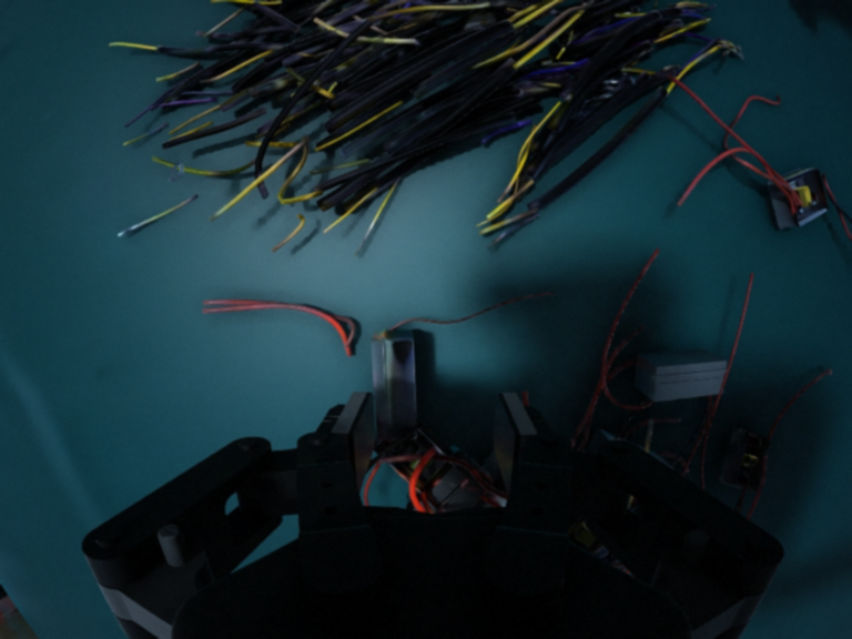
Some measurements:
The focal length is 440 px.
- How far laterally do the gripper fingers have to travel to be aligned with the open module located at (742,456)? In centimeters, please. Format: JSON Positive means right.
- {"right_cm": 18.0}
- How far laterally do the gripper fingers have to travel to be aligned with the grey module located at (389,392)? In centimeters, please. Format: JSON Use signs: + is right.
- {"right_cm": -1.9}
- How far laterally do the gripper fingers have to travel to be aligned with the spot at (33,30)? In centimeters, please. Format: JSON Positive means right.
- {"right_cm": -28.9}
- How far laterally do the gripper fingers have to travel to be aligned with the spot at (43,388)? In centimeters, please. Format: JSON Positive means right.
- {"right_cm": -27.4}
